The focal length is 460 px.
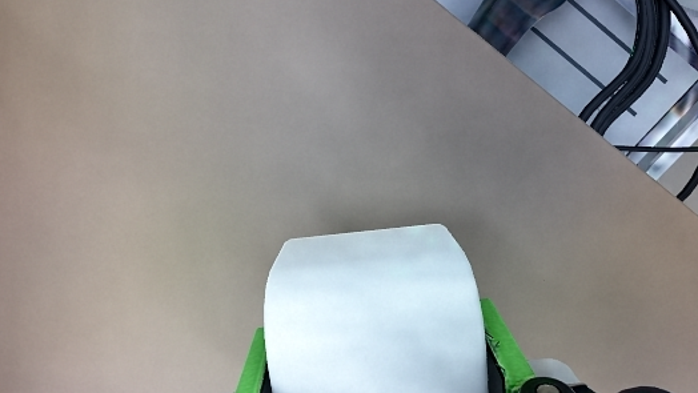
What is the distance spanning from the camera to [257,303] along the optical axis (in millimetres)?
242

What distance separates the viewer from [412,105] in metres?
0.220

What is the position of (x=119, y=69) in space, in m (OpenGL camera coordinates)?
(-0.112, 0.061, -0.219)

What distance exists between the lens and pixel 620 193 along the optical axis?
0.227 metres

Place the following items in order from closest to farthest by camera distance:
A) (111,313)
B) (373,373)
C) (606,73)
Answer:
(373,373) < (111,313) < (606,73)

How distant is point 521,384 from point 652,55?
0.756ft

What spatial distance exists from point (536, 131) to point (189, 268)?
188 mm

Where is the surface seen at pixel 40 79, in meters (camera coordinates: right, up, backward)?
(-0.152, 0.058, -0.220)

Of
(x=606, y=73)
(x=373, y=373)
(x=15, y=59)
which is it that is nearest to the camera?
(x=373, y=373)

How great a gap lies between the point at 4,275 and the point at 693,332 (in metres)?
0.365

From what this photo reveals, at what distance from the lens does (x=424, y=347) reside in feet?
0.403

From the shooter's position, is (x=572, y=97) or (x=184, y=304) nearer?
(x=184, y=304)

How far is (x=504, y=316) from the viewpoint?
0.241 metres

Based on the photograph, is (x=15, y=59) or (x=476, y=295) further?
(x=15, y=59)

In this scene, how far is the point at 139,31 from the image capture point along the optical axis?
0.215 m

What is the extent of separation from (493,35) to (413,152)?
0.134 m

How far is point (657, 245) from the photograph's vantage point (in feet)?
0.761

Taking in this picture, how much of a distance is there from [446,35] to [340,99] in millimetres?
57

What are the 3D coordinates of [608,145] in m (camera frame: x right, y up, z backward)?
(0.123, 0.024, -0.223)

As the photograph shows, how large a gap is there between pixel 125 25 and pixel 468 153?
0.175m

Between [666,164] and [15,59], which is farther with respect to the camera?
[666,164]

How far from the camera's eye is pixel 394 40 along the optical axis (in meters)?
0.215

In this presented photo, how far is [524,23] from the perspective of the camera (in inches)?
11.95
